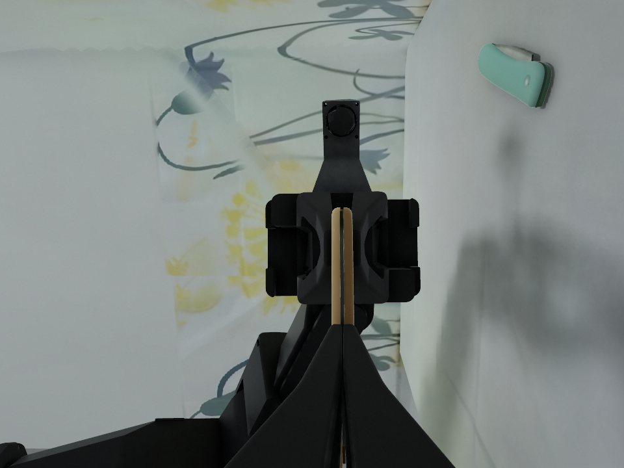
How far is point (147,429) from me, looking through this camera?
18.2 inches
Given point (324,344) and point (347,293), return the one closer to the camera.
point (324,344)
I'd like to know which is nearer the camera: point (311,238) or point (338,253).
point (338,253)
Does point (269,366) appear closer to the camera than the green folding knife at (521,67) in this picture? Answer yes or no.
no
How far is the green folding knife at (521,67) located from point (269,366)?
14.7 inches
